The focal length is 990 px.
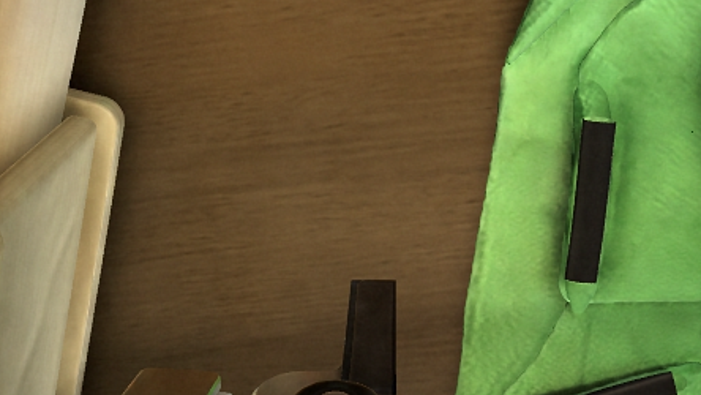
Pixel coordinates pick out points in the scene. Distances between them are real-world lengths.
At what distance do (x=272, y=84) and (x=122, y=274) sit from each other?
0.265 feet

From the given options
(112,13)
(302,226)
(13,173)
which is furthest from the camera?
(302,226)

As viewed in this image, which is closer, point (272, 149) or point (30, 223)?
point (30, 223)

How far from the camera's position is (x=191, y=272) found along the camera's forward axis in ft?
1.052

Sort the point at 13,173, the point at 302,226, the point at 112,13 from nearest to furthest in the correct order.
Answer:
the point at 13,173 → the point at 112,13 → the point at 302,226

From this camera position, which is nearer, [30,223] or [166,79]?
[30,223]

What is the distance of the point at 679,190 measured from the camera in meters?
0.291

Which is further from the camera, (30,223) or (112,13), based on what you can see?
(112,13)

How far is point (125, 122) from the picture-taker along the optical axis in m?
0.304

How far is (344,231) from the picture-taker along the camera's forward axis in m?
0.313

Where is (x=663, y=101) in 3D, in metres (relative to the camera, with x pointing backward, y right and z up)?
(-0.284, 0.090, 0.028)

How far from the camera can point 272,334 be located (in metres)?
0.327

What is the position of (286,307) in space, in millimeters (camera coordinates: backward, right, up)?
(-323, -21, -35)

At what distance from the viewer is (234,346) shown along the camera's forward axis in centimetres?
32.9

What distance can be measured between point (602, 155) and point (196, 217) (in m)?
0.126

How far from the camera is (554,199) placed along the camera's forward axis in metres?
0.304

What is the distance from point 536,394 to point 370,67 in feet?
0.393

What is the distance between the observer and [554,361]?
31.9cm

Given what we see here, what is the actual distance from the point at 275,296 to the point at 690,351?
13.4 cm

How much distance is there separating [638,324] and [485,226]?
58 millimetres

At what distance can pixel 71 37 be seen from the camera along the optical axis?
279 millimetres

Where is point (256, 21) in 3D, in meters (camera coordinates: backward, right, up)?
(-0.291, -0.027, 0.052)

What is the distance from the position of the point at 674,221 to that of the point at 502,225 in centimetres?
5.1
